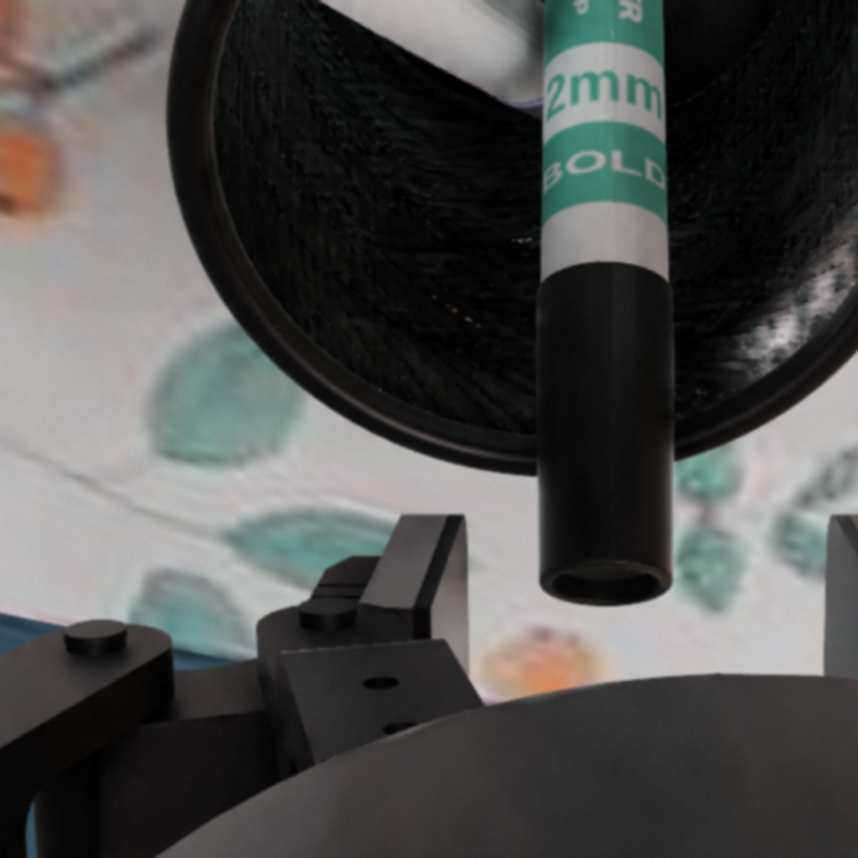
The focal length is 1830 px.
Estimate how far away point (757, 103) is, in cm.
28.6
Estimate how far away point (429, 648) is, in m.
0.133
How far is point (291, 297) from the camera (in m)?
0.230
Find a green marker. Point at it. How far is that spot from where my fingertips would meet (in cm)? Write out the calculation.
Where the fingertips would meet: at (647, 618), depth ≈ 19.5 cm
Green marker: at (617, 180), depth ≈ 23.1 cm
Ahead = object depth − fingertip depth = 23.1 − 19.5 = 3.6 cm
Right of the fingertips ≈ -0.3 cm
Down from the fingertips ≈ -5.1 cm
Total distance = √(ahead² + right² + down²) = √(3.6² + (-0.3)² + (-5.1)²) = 6.2 cm
